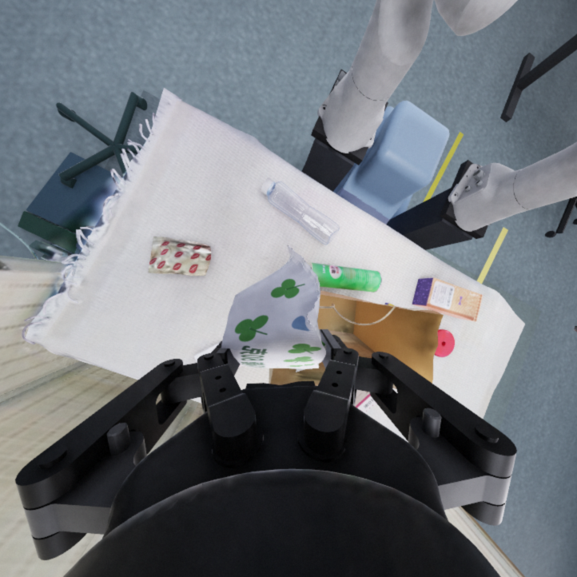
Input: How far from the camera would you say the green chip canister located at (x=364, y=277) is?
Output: 20.1 inches
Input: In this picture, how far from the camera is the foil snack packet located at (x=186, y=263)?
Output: 18.4 inches
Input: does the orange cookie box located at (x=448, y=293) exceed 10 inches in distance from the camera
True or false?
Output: True
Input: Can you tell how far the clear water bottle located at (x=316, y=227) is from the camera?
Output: 19.5 inches
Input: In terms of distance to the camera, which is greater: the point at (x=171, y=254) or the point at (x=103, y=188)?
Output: The point at (x=103, y=188)
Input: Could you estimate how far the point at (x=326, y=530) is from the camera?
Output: 0.7 inches
